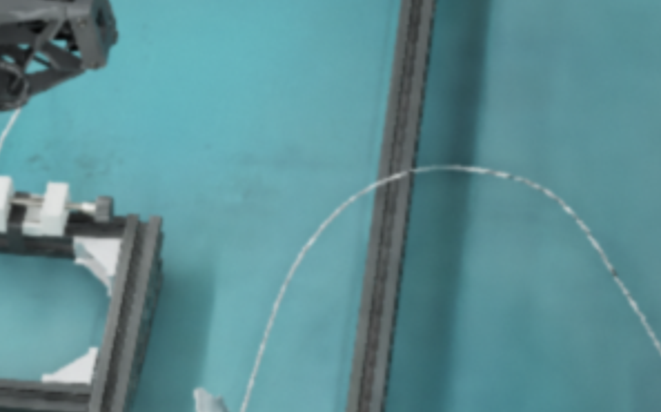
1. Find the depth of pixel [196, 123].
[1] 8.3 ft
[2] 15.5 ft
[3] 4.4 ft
1
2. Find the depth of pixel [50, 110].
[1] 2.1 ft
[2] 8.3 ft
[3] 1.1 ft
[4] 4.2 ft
2
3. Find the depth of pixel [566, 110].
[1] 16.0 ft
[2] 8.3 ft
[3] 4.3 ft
2
